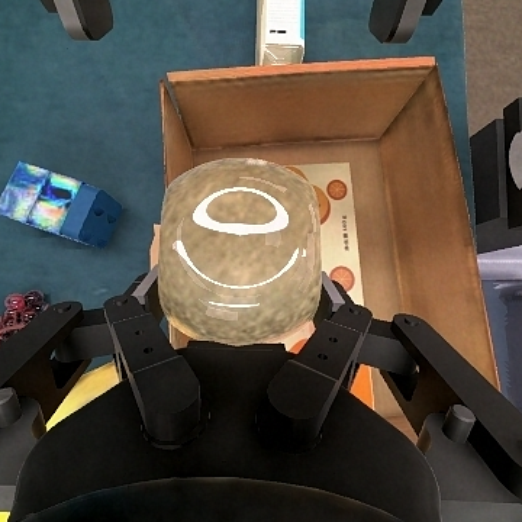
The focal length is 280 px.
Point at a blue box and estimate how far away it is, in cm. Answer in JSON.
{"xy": [65, 203], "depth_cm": 29.1}
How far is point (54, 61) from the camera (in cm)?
38.5
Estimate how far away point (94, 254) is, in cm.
34.6
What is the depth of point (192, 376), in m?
0.063
